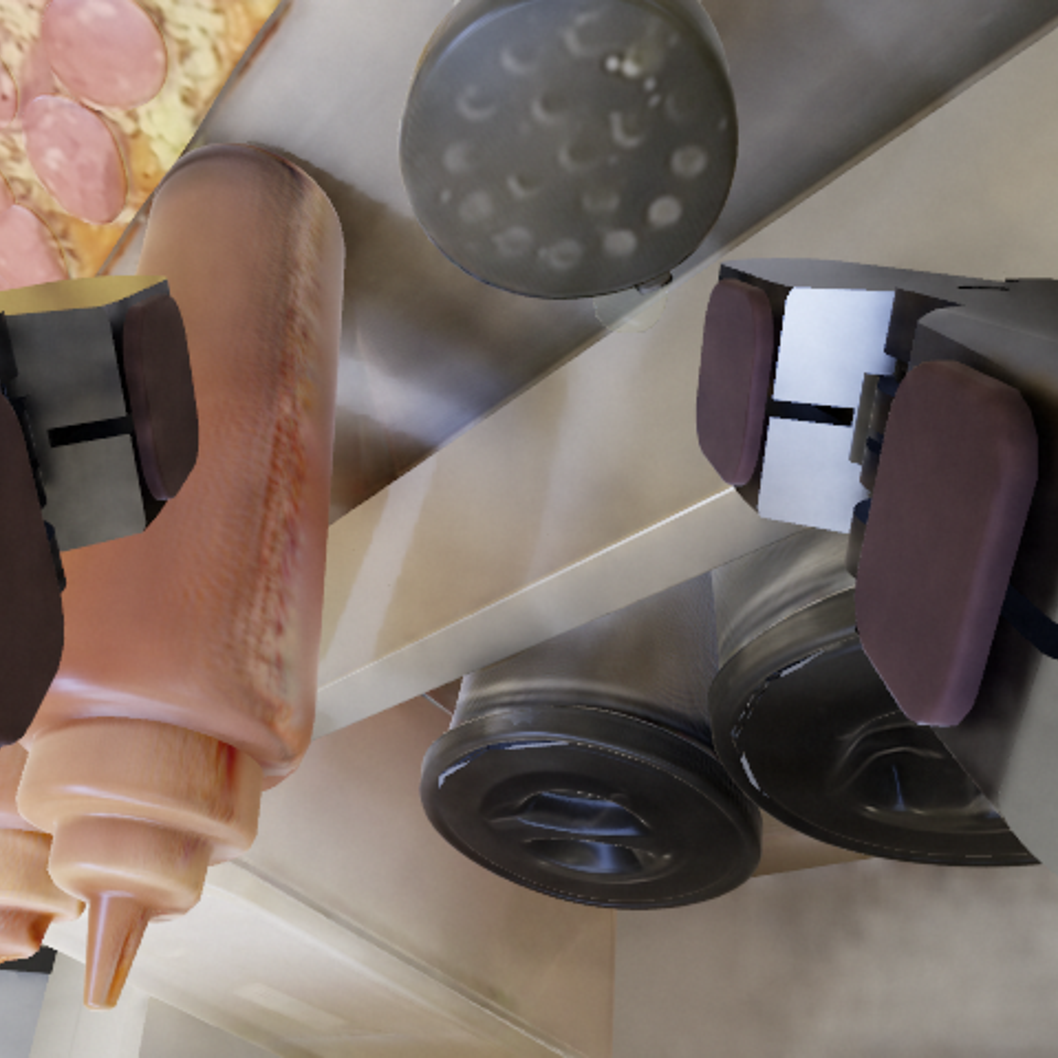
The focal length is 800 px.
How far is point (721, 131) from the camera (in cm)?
17.5
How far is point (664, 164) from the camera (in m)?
0.18
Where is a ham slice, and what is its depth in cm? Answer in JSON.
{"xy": [104, 65], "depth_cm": 24.8}
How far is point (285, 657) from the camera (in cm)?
19.2
